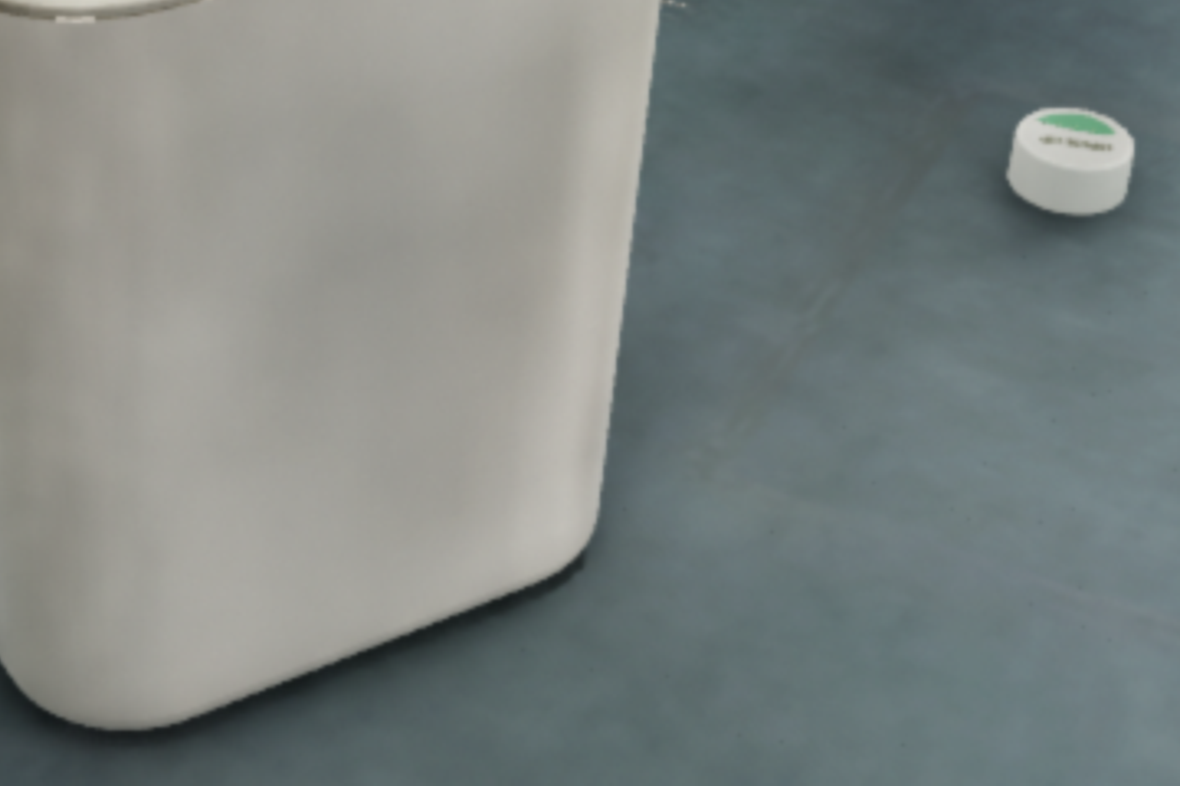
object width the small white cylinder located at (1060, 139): 3.0 centimeters
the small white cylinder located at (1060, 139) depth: 66.5 centimeters
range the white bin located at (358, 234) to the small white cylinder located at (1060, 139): 26.9 centimeters
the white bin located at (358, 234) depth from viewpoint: 44.6 centimeters
